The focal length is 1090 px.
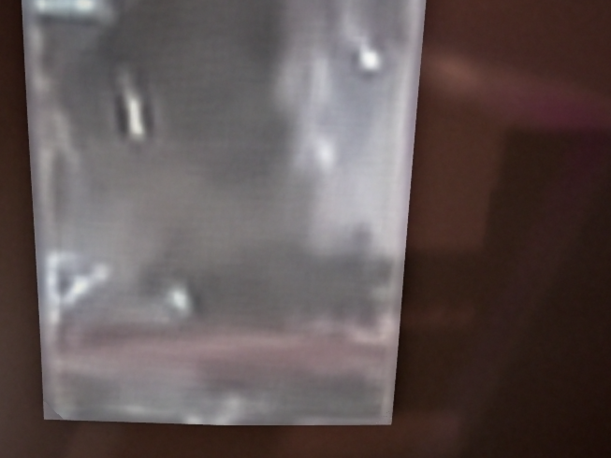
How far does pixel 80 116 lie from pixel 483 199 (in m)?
0.054

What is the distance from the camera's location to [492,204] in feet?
0.480

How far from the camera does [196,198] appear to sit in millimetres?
136

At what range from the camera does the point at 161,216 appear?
137 millimetres

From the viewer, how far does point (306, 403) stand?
6.06 inches

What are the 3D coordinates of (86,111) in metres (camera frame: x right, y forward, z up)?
(-0.027, 0.129, 0.014)

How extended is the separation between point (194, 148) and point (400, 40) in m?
0.028

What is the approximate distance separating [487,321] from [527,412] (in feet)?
0.058

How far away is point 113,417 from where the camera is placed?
0.150m

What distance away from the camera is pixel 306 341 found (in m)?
0.149

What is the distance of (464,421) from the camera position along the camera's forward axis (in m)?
0.162

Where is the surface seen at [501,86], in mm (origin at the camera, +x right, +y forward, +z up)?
(25, 139, 18)

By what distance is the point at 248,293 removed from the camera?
0.144 m

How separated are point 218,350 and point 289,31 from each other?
0.148ft

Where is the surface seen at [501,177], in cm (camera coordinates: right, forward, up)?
(2.6, 14.5, 0.7)

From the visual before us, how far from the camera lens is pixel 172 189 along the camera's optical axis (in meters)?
0.135

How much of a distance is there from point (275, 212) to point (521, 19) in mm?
39

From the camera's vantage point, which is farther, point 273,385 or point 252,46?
point 273,385
